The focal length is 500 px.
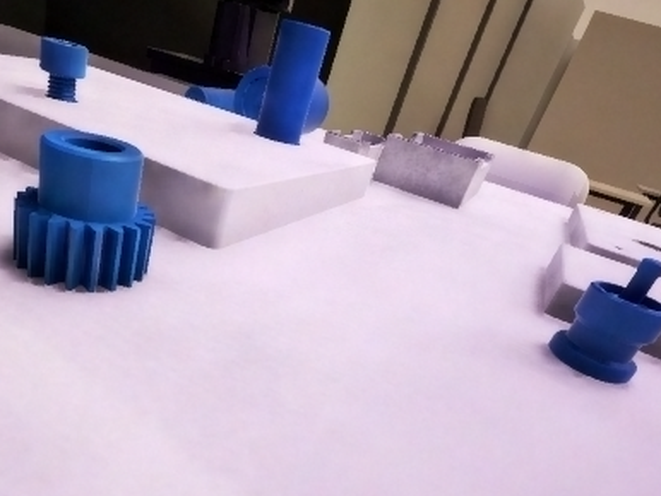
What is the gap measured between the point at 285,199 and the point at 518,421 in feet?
0.244

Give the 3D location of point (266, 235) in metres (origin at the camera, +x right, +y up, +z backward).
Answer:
(-0.017, 0.003, -0.124)

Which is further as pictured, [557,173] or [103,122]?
[557,173]

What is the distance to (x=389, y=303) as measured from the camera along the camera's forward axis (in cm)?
10.7

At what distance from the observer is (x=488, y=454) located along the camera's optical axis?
68 millimetres

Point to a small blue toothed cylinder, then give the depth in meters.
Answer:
(100, 228), 0.070 meters

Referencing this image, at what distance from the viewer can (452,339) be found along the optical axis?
10.0 centimetres

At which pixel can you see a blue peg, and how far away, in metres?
(290, 55), 0.168 metres

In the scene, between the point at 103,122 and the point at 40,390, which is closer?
the point at 40,390

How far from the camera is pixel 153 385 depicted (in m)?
0.057

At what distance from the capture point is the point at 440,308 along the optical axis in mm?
113

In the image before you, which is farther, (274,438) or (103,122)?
(103,122)

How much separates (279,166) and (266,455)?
0.094 metres

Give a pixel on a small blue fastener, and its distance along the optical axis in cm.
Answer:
(72, 64), 13.4 cm

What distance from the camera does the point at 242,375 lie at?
0.215 ft

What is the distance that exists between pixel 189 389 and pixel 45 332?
2.1 centimetres

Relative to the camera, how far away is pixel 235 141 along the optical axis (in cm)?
15.3

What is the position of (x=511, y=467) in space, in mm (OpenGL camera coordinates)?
(22, -29, -67)

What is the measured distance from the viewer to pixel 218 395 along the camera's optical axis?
0.060m
